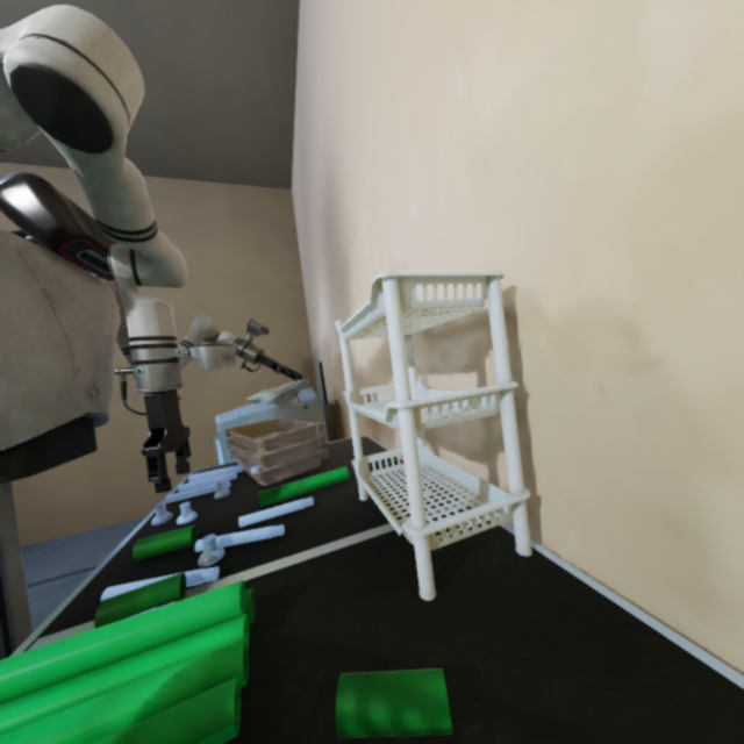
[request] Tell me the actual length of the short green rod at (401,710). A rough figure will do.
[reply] approx. 8cm
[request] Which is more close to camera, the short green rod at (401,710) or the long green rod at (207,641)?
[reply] the short green rod
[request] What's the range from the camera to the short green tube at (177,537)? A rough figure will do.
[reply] approx. 43cm
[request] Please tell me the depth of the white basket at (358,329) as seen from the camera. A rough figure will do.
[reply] approx. 42cm
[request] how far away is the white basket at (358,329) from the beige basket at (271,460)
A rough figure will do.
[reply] approx. 45cm
